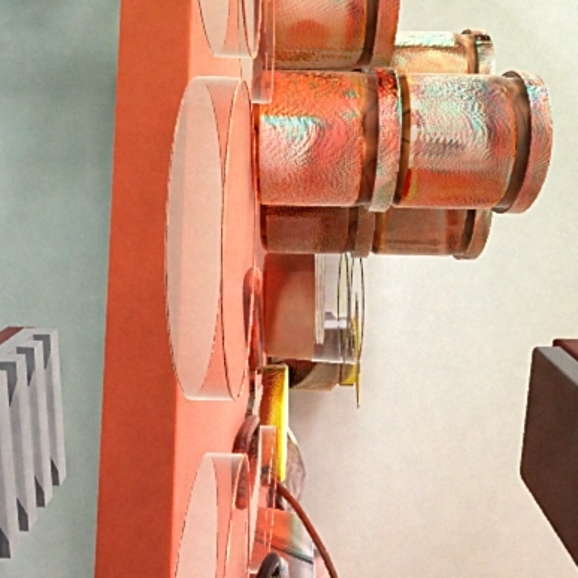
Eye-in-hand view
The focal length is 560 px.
[request] How far do the fingertips need to slide left or right to match up with the jar at (x=320, y=36)? Give it in mm. Leave out the unit. Count right as positive.
[reply] 13
[request] You're trying to reach the clear lid at (x=214, y=241). Move left or right?
[reply] left
[request] What forward advance puts the fingertips level with the jar at (x=320, y=36)? Give it in mm. Leave out the unit.
[reply] 277
[request] Tell me how far the end effector's fingertips are from pixel (x=262, y=378). Give it in mm. Leave out the unit.
[reply] 421
[request] How should the TCP move, along its own three axes, to reach pixel (x=286, y=97)? Give it in mm. Leave out the unit. Count right and down and forward as positive.
[reply] (-7, -52, 251)
